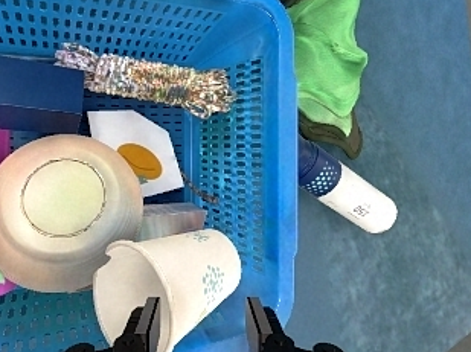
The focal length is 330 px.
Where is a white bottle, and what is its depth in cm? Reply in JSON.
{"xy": [371, 206], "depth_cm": 36.8}
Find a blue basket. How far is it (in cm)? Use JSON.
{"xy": [247, 23], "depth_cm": 25.8}
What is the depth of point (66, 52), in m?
0.257
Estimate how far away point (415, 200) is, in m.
0.474
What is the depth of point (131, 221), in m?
0.233
